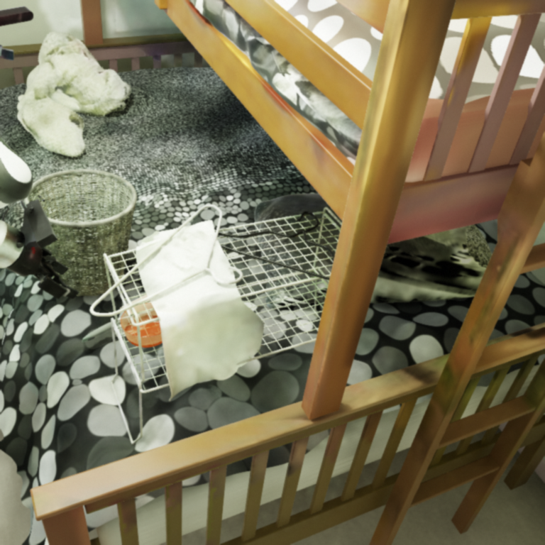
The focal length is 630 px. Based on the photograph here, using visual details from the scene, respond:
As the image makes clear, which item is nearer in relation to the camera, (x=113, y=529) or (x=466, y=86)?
(x=466, y=86)

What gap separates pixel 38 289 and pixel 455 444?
164.0 centimetres

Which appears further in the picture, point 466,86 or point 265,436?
point 265,436

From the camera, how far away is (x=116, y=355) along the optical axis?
1603 millimetres

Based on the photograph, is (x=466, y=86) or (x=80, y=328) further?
(x=80, y=328)

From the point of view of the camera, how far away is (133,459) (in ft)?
4.063

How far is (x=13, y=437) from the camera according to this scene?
1.633 m

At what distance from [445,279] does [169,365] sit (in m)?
0.914

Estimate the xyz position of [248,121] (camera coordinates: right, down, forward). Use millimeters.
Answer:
(-101, -621, 2605)

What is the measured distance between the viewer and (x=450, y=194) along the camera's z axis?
3.526ft

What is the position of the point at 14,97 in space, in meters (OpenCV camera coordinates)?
(-1.052, -0.714, 2.580)

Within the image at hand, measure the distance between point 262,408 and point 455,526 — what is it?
1.070 m

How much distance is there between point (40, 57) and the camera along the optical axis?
2.533m

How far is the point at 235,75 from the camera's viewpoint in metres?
1.369

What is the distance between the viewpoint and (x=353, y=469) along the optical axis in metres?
1.640

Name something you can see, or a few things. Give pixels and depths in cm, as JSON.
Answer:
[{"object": "wicker trash can", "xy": [91, 269], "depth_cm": 167.1}, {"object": "cream blanket", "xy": [50, 84], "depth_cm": 249.6}, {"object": "white hanger", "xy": [121, 310], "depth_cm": 122.1}, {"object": "black hanger", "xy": [249, 235], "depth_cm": 146.5}, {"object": "white cloth", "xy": [202, 317], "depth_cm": 126.4}]

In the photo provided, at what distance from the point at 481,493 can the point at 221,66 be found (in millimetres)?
1519

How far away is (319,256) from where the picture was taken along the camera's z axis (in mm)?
1793
